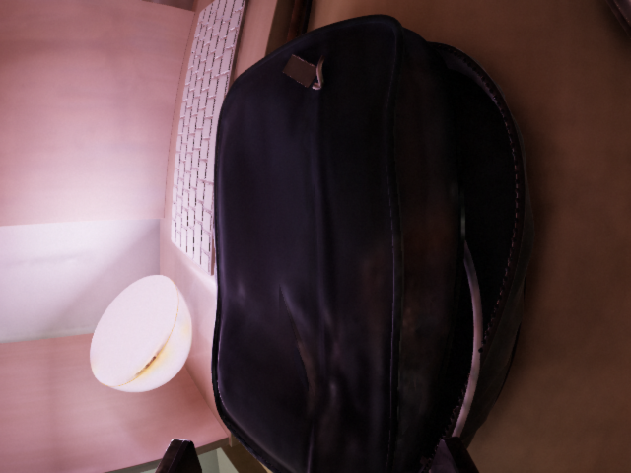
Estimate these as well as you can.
Prompt: By how much does the camera's distance to the white lamp at <145, 332> exceed its distance to the point at <240, 175>? Report lengths in cm. Answer in JSON.
Response: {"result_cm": 11.1}

Prompt: Please determine how far apart the white lamp at <145, 332> and the point at <122, 395> are. Report lengths in cm. Answer in JSON.
Response: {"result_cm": 12.3}

Prompt: Any idea how far the point at <240, 175> is from the point at <178, 86>? Report lengths in cm. Answer in JSON.
Response: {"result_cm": 28.7}

Prompt: Give me the range from the camera to the point at <43, 127>. Report lengths in cm. Answer in JSON.
Response: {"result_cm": 24.7}

